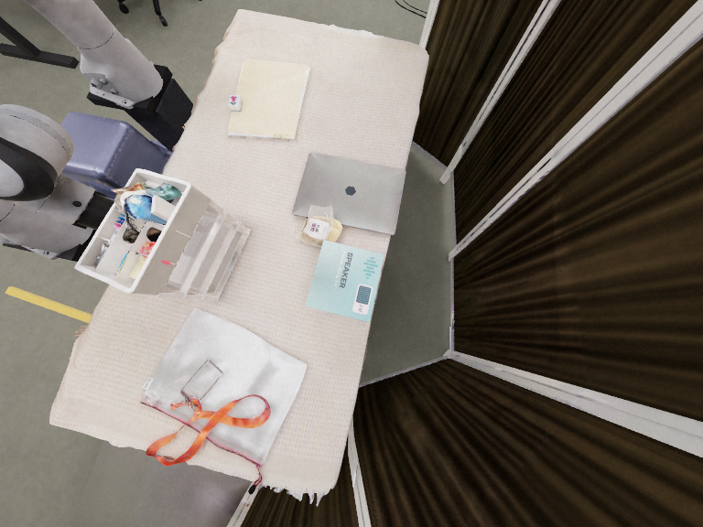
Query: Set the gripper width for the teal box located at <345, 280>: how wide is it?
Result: Approx. 14.7 cm
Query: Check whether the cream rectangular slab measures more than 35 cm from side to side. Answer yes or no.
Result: No
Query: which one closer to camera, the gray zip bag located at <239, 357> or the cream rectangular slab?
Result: The gray zip bag
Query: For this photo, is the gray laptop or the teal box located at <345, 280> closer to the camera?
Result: The teal box
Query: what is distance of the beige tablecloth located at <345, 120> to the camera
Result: Approx. 72.6 cm
